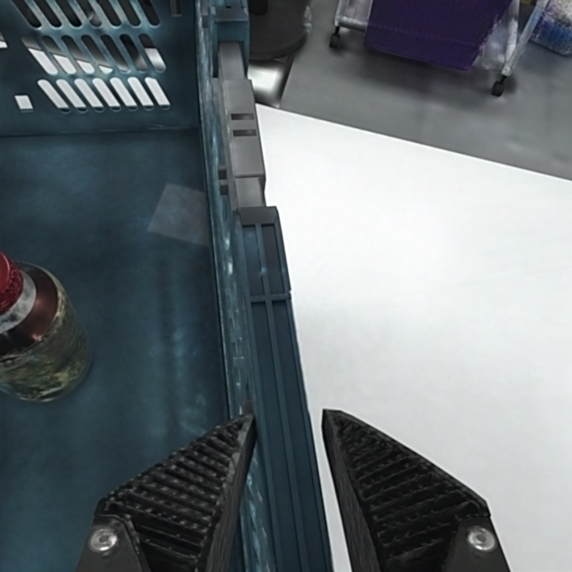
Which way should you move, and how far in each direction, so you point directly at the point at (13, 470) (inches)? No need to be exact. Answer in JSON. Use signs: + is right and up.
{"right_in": -7, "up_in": -6}
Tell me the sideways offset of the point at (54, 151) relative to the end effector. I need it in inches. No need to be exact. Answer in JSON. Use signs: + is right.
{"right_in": -8}
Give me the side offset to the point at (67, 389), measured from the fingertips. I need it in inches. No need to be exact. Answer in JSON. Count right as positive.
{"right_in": -6}
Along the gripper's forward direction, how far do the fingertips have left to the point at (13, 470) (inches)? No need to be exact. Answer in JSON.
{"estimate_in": 5}
